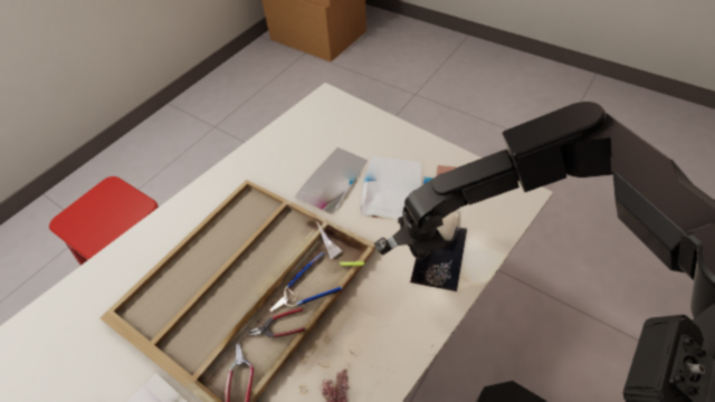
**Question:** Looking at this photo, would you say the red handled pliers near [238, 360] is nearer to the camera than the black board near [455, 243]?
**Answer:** yes

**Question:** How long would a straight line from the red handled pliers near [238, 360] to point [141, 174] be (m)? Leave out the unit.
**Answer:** 1.64

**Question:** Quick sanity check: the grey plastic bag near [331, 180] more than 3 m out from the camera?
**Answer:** no

